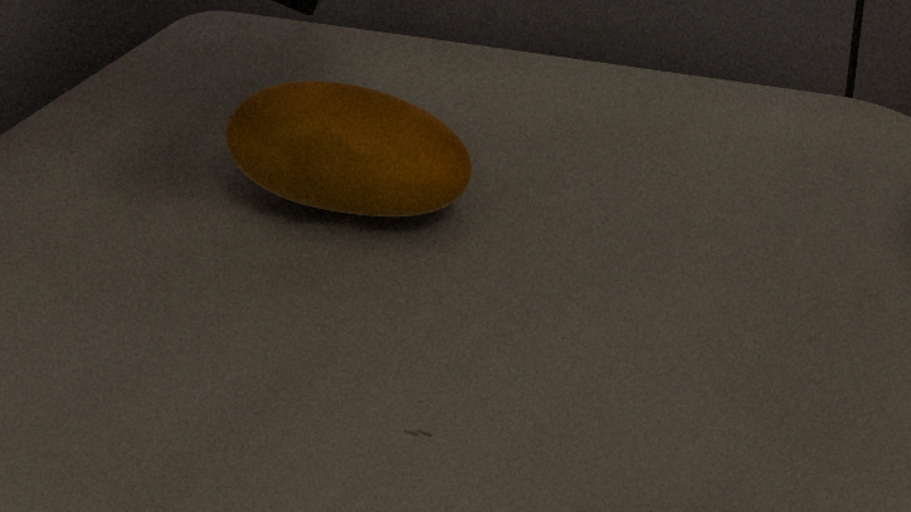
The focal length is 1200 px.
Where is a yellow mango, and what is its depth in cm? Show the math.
Position in the image: (303, 144)
Edge pixels: (226, 124), (471, 173)
Size in the image = √((471 - 226)² + (173 - 124)²) = 250 px
True size ≈ 11.2 cm
Depth = focal length · true size / size in the image = 1200 · 11.2 / 250 = 53.8 cm
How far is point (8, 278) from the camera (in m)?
0.521
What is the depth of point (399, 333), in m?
0.455
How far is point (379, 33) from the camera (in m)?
0.700
